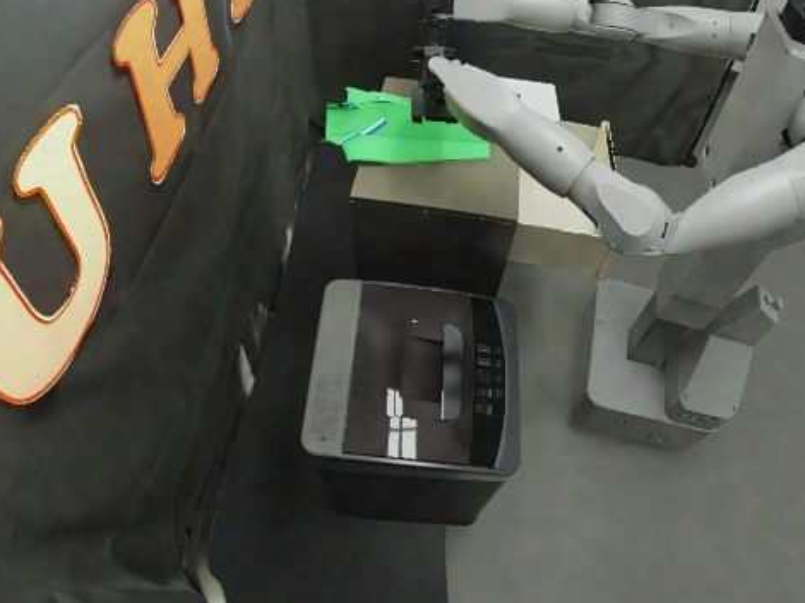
The physical width of the dark washing machine lid comes out to 10 inches.
From where the picture was taken, the dark washing machine lid is about 46 inches away.
